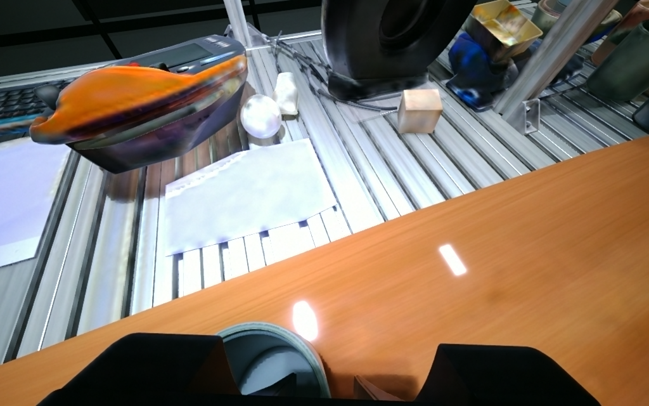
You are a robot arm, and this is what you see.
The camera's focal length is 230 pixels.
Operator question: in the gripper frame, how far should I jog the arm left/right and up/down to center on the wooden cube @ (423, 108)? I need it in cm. The sideways and vertical offset from the gripper's axis to the wooden cube @ (423, 108) is 12.8 cm to the right and 18.6 cm up.
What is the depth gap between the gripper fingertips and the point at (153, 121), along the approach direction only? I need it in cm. Close to 12.2 cm.
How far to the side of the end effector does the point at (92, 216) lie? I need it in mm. For the point at (92, 216): 274 mm to the left.
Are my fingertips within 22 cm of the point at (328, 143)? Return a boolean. false
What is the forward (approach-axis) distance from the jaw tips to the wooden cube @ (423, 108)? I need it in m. Roughly 0.226 m.
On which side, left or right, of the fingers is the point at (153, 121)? I'm going with left.
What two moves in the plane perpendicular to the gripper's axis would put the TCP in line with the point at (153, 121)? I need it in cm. In the gripper's frame, pointing the fingers straight at the point at (153, 121) calls for a shift of 16.7 cm to the left and 15.7 cm up.
